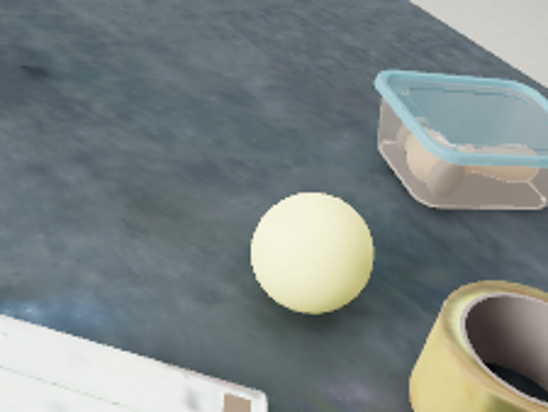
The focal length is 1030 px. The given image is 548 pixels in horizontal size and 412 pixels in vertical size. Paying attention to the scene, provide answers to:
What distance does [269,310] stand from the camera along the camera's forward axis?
623 mm

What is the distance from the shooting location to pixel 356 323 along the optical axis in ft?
2.085

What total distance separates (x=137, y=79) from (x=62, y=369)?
0.353 meters

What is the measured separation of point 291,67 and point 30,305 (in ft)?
1.336

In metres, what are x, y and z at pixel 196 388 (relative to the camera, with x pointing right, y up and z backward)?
(-0.039, -0.092, -0.522)

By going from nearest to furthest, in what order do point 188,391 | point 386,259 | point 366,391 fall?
1. point 188,391
2. point 366,391
3. point 386,259

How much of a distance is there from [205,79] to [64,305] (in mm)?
316

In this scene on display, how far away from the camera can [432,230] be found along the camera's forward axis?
0.749 metres

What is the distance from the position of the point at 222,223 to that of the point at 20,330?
0.192m

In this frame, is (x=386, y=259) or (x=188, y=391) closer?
(x=188, y=391)

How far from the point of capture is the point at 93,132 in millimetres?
734

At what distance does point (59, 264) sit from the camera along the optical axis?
60.8 centimetres

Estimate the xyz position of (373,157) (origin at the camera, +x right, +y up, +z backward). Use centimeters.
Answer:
(8.0, 3.8, -81.6)

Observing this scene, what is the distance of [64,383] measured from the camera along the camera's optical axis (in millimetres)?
503

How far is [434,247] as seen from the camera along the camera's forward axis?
731 millimetres

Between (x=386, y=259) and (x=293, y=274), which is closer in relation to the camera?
(x=293, y=274)

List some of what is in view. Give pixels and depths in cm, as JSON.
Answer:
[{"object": "clear plastic container", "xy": [405, 149], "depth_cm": 77.7}, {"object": "yellow ball", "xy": [293, 264], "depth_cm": 58.8}]

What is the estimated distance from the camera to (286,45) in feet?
3.097
